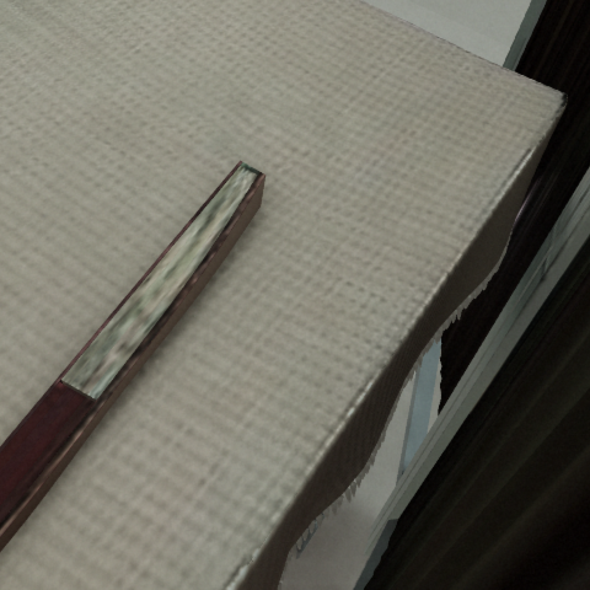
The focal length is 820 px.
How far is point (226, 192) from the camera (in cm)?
52.7
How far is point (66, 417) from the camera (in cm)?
43.8
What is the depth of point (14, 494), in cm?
41.3
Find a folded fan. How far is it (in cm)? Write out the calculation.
Position in the image: (10, 478)
Opposite edges: (62, 372), (108, 410)
Size in the image = sqrt((108 - 62)^2 + (410 - 372)^2) = 60 px
Physical size: about 3.3 cm
Distance = focal length * physical size / size in the image = 820 * 3.3 / 60 = 45.1 cm
